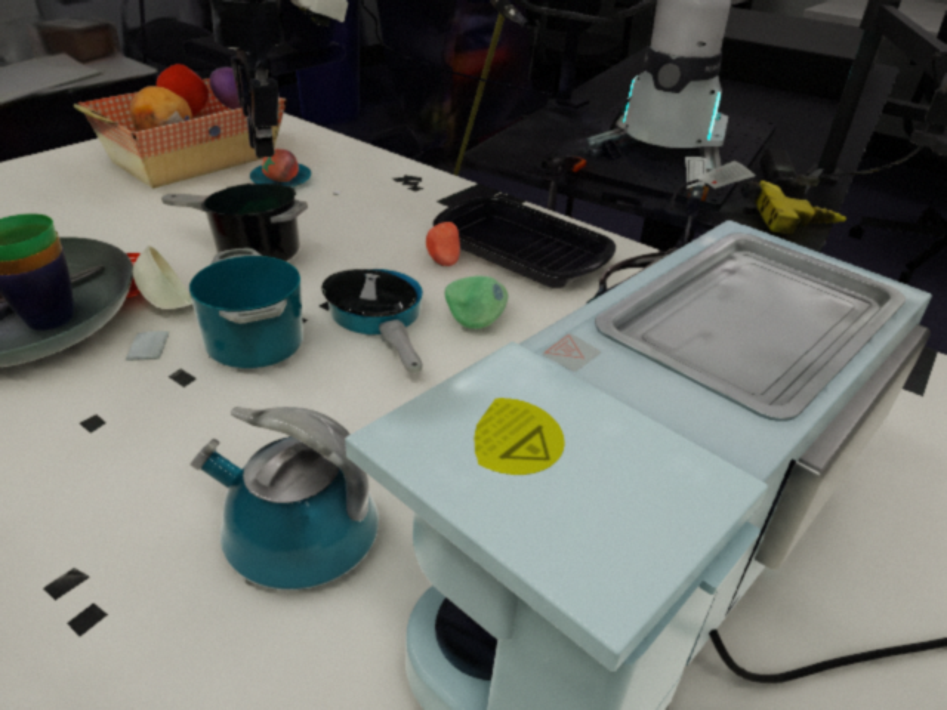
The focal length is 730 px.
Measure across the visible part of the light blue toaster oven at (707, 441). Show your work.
True size ≈ 46.7 cm
Edges: (405, 637), (932, 296)
Size in pixels = sqrt((932 - 405)^2 + (637 - 296)^2) = 628 px
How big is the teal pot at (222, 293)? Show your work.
True size ≈ 10.7 cm
Edges: (195, 310), (301, 306)
Size in pixels = sqrt((301 - 195)^2 + (310 - 306)^2) = 106 px
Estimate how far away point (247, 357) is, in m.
0.77
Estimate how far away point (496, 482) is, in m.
0.38
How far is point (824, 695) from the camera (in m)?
0.52
